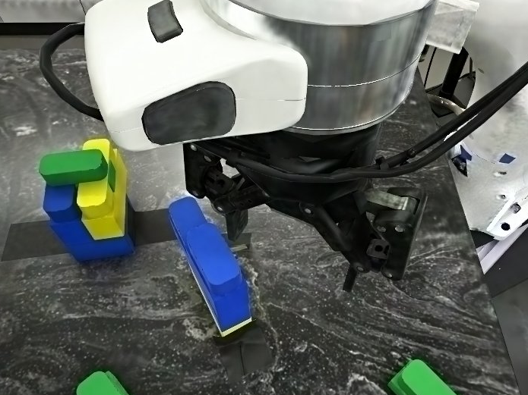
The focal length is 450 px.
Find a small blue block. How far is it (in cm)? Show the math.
Pixel: (61, 221)
Edges: (56, 185), (74, 243)
Size in pixels = √((74 - 56)² + (243 - 185)²) = 61 px
True size ≈ 6.6 cm
Depth = focal length × true size / size in pixels = 450 × 6.6 / 61 = 48.7 cm
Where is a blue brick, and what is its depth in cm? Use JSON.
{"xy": [89, 253], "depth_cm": 50.3}
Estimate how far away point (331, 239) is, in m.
0.262
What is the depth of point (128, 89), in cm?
14.3
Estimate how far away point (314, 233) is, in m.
0.544
